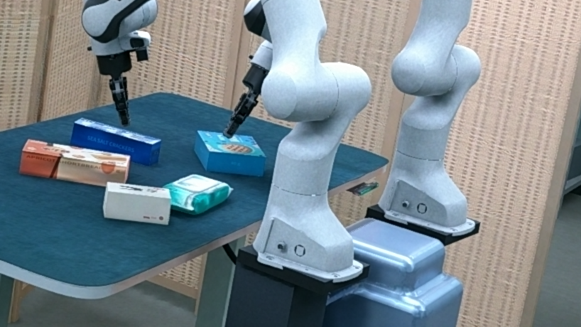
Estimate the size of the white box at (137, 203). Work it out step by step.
Real size ≈ 13.3 cm
Edges: (104, 199), (170, 207)
Size in pixels = sqrt((170 - 104)^2 + (207 - 199)^2) = 66 px
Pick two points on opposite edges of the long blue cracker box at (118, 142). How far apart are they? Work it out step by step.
Real size ≈ 21.2 cm
Edges: (72, 130), (158, 154)
Size in pixels = sqrt((158 - 72)^2 + (154 - 130)^2) = 89 px
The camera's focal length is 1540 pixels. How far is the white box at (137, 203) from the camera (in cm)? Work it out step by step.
Depth = focal length * real size / size in pixels = 1540 * 13.3 / 66 = 310.3 cm
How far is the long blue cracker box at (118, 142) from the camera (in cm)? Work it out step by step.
Depth = focal length * real size / size in pixels = 1540 * 21.2 / 89 = 366.8 cm
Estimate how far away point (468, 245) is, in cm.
428.3
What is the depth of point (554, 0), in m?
4.112
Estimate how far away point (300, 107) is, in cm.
288.1
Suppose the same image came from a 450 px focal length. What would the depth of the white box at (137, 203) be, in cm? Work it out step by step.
Depth = focal length * real size / size in pixels = 450 * 13.3 / 66 = 90.7 cm
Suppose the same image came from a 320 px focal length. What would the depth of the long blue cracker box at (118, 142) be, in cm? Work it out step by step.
Depth = focal length * real size / size in pixels = 320 * 21.2 / 89 = 76.2 cm
